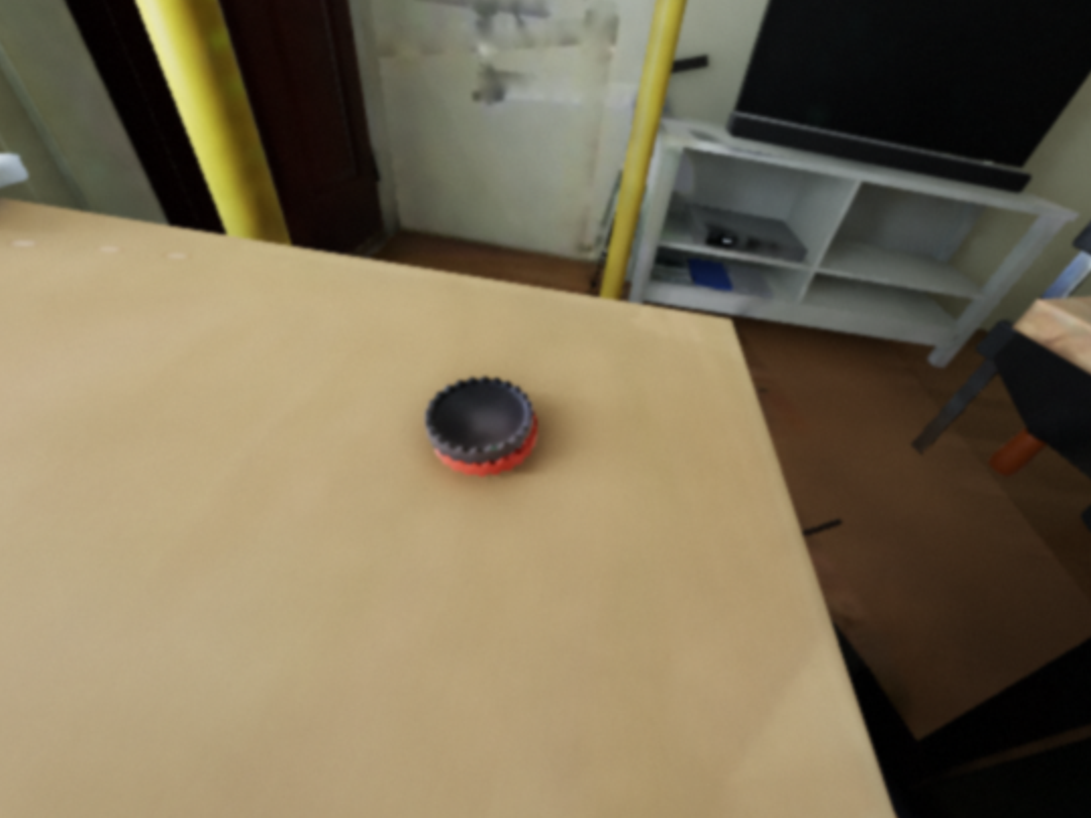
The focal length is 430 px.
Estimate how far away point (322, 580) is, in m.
0.101
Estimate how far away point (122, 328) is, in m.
0.153
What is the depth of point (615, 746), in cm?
8.7
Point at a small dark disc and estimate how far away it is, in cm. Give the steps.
Location: (473, 411)
Edge pixels: (424, 420), (533, 420)
Apparent span = 533 - 424 = 109 px
Actual span ≈ 3.2 cm
Distance = focal length * actual span / apparent span = 430 * 3.2 / 109 = 12.6 cm
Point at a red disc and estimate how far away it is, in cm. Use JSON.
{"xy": [477, 467], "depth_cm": 12.6}
